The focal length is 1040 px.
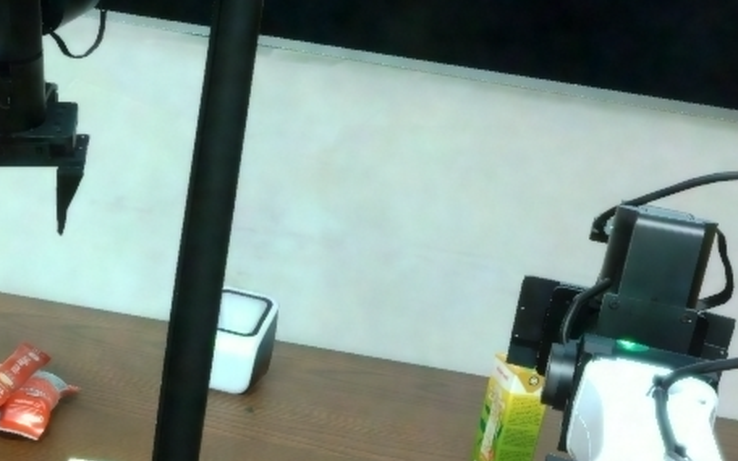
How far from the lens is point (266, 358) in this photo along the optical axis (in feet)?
3.88

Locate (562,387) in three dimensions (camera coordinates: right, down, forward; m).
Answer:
(0.104, 0.086, 0.583)

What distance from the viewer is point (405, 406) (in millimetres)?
1215

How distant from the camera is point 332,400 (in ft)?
3.89

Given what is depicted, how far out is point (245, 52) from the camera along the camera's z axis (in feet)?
1.71

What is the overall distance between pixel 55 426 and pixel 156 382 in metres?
0.18

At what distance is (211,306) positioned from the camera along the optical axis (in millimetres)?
549

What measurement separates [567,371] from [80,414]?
22.77 inches

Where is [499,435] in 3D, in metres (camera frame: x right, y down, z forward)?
(0.120, 0.193, 0.990)

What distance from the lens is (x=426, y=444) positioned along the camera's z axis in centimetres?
111.2

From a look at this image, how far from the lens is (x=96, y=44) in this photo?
31.84 inches

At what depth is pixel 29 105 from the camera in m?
0.75

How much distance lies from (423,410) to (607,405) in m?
0.74
